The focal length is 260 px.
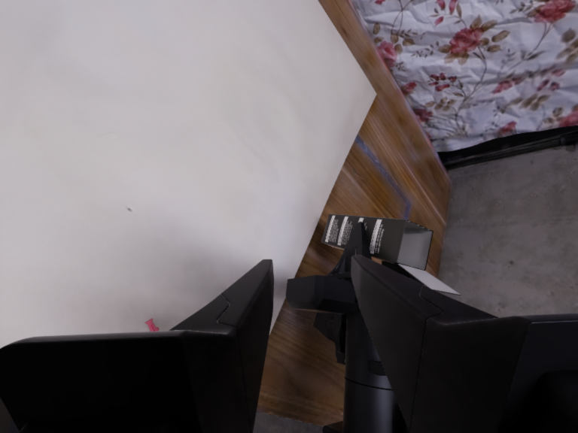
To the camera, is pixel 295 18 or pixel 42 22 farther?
pixel 295 18

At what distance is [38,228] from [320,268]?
339 mm

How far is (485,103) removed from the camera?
0.66m

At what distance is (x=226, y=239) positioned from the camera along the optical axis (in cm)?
30.4

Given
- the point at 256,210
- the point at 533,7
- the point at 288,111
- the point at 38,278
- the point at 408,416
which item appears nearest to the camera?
the point at 408,416

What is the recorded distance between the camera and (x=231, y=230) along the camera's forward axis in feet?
1.01

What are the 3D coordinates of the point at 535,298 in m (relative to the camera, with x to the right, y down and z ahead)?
(0.537, 0.178, 0.572)

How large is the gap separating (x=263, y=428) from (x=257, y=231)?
0.80 m

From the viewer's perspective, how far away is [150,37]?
10.56 inches

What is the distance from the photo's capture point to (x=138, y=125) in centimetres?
25.3

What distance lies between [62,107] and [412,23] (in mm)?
646

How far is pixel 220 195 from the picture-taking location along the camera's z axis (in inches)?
11.95

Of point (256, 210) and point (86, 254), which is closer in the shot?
point (86, 254)

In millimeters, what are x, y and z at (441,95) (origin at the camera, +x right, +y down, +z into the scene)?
(387, -308, 666)

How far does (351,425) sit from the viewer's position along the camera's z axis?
228 mm

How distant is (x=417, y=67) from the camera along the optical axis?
623 millimetres

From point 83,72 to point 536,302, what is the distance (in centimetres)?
84.8

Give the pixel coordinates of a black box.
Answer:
(411, 249)
